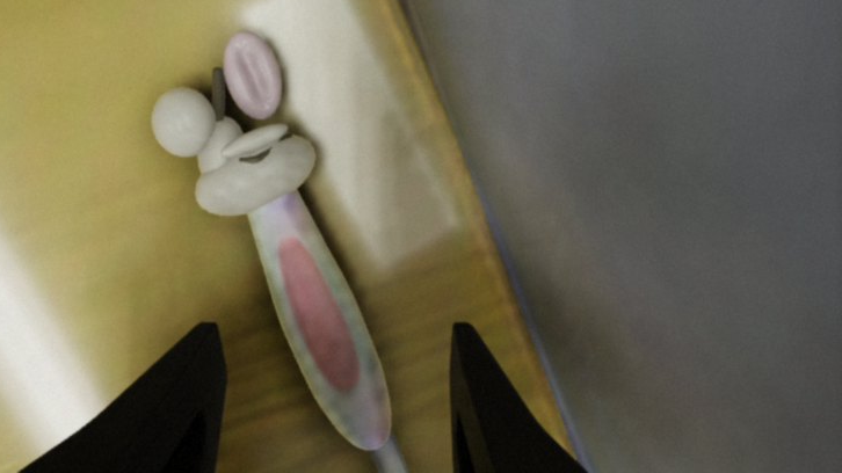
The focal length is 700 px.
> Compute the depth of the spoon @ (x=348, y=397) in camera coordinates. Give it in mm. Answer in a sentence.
It's roughly 161 mm from the lens.
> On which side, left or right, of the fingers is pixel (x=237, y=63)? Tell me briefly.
Confirmed: left.
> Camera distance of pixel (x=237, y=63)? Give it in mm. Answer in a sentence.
It's about 152 mm away.
